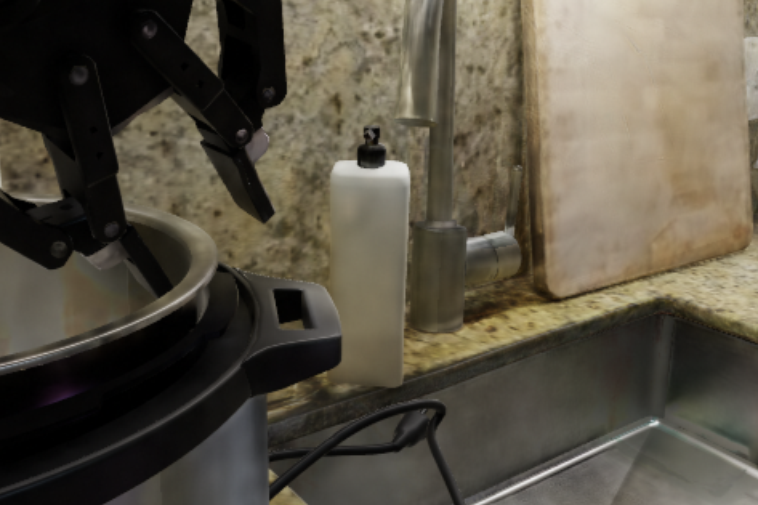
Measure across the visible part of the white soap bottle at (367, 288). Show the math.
Physical span ~ 17.6 cm
Endpoints: (366, 384), (370, 168)
Apparent span = sqrt((370 - 366)**2 + (384 - 168)**2) = 216 px
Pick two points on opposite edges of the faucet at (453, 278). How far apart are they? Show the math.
Physical span ~ 10.6 cm
Endpoints: (451, 331), (456, 219)
Apparent span = sqrt((456 - 451)**2 + (331 - 219)**2) = 112 px
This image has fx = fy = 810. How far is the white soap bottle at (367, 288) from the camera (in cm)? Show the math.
Distance from the camera = focal length * physical span / apparent span = 810 * 17.6 / 216 = 66.0 cm
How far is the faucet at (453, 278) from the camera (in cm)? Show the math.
Distance from the camera = focal length * physical span / apparent span = 810 * 10.6 / 112 = 76.7 cm
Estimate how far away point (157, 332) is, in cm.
25.2
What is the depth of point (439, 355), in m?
0.715
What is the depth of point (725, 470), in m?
0.821
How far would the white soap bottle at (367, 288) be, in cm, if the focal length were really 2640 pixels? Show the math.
Distance from the camera = focal length * physical span / apparent span = 2640 * 17.6 / 216 = 215.1 cm
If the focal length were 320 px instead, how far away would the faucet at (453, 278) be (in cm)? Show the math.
Distance from the camera = focal length * physical span / apparent span = 320 * 10.6 / 112 = 30.3 cm
